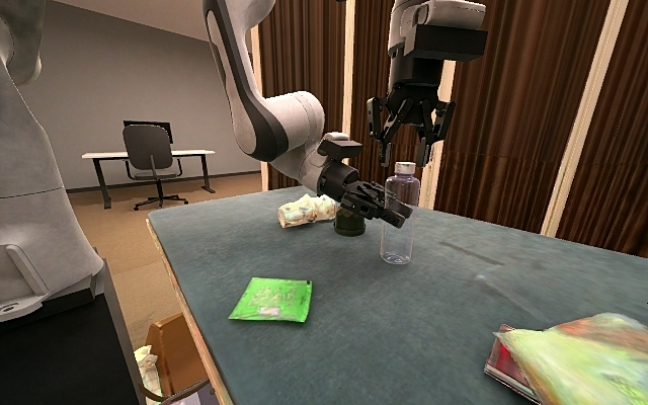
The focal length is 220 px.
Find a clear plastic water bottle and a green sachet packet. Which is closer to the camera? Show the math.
Clear plastic water bottle: pixel (398, 241), depth: about 37.9 cm
Green sachet packet: pixel (287, 303), depth: about 31.0 cm
Depths: 31.0 < 37.9
Closer to the camera: green sachet packet
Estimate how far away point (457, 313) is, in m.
0.299
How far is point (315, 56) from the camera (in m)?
1.074
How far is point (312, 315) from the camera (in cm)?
29.5
